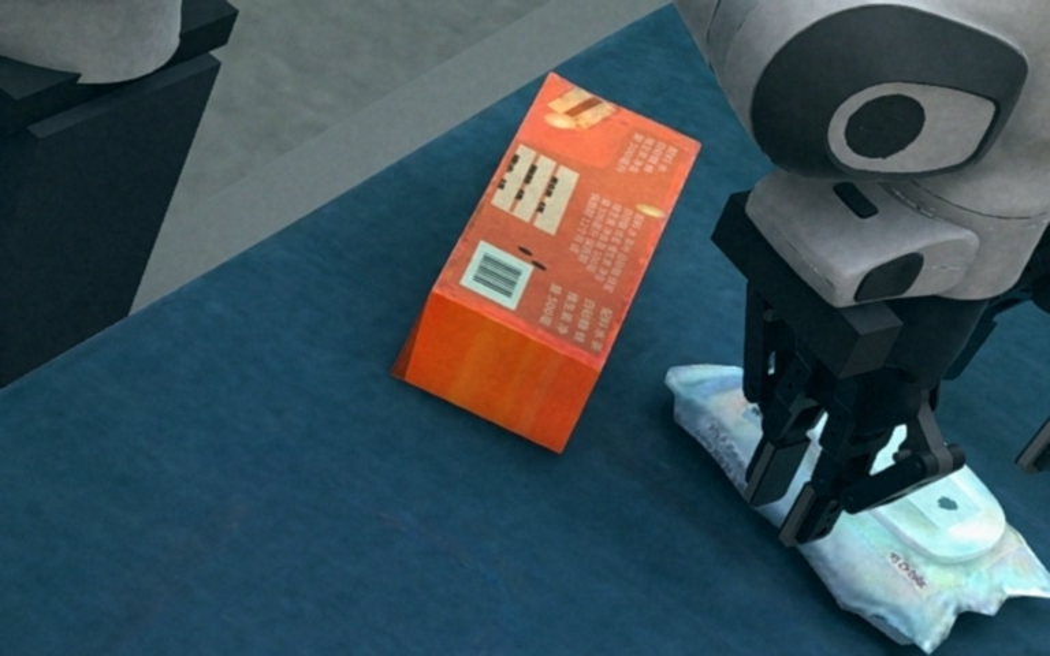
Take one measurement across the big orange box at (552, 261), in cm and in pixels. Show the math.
Physical size: about 8.6 cm
Opposite edges: (469, 221), (631, 300)
Size in the image = sqrt((631 - 469)^2 + (300 - 221)^2) = 180 px
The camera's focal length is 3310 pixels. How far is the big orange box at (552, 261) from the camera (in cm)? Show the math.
Depth = focal length * physical size / size in the image = 3310 * 8.6 / 180 = 158.1 cm
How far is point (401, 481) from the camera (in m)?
1.499
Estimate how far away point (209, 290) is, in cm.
155.7
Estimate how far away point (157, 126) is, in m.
1.696
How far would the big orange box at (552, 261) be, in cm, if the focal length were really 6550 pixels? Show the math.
Depth = focal length * physical size / size in the image = 6550 * 8.6 / 180 = 312.9 cm
